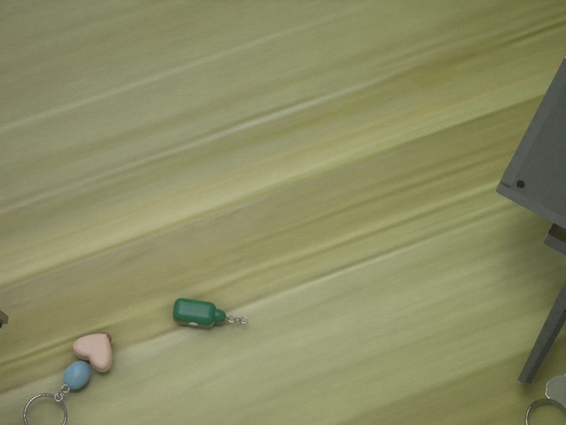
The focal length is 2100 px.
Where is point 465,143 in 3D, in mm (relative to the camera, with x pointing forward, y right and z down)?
(1179, 103, -39)

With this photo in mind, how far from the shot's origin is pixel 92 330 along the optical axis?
112.4cm

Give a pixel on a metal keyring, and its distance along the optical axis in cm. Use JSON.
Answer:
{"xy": [553, 394], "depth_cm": 112.9}

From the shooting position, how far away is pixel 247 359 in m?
1.125

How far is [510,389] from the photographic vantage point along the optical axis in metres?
1.131

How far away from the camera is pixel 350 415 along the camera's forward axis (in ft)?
3.669

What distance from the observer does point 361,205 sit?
3.809ft

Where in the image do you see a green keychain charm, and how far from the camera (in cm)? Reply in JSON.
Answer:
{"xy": [196, 315], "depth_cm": 112.0}

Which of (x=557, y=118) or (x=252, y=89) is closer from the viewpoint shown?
(x=557, y=118)

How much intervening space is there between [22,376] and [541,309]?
284 millimetres

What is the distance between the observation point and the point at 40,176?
1152 mm

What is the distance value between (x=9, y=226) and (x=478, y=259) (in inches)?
10.15

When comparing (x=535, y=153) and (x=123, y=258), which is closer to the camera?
(x=535, y=153)

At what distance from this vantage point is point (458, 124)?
1183 mm

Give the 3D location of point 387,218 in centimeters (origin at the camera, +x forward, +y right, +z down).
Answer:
(115.9, 5.8, 0.4)

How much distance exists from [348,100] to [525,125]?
0.102 m

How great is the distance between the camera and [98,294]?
1131 mm

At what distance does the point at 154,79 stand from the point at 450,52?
17.0 centimetres

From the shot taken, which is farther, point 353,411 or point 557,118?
point 353,411
